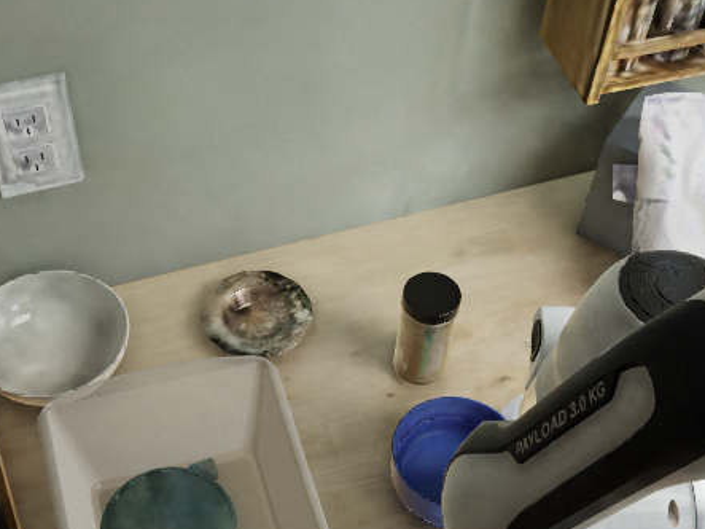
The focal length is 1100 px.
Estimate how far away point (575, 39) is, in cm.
92.8
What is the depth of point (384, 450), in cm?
95.9
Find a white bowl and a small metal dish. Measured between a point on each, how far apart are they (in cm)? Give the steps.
White bowl: pixel (51, 340), depth ~ 101.4 cm
Small metal dish: pixel (245, 301), depth ~ 104.8 cm
Difference in the image plane ~ 18.1 cm
Depth difference = 104.8 - 101.4 = 3.4 cm
Distance = sqrt(difference in the image plane**2 + depth difference**2) = sqrt(18.1**2 + 3.4**2) = 18.4 cm
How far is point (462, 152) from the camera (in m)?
1.087
